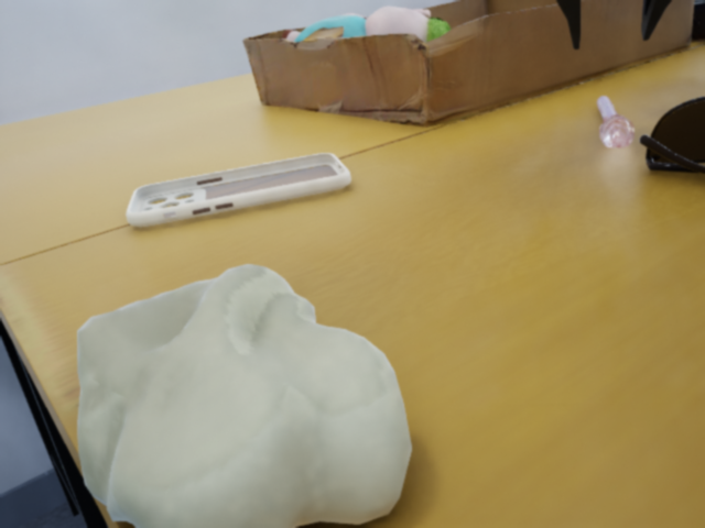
[request] Estimate depth: the pink pen seen at 616,131.
a. 119.1 centimetres b. 71.6 centimetres c. 43.1 centimetres d. 198.1 centimetres
[reply] c. 43.1 centimetres
[request] Camera-wise, the point at 197,268 or the white rimmed phone case seen at 229,194, which is closer?
a. the white rimmed phone case seen at 229,194 b. the point at 197,268
[reply] b. the point at 197,268
[request] Quick one: depth of the point at 528,314?
a. 36.7 centimetres b. 24.6 centimetres
[reply] b. 24.6 centimetres
[request] If I'm looking through this camera, how far away is the point at 578,51?
a. 39.2 centimetres b. 66.1 centimetres
[reply] b. 66.1 centimetres
[request] Find the distance between the point at 235,431 and the camera.
a. 4.2 centimetres b. 14.1 centimetres c. 25.6 centimetres d. 7.7 centimetres
[reply] b. 14.1 centimetres
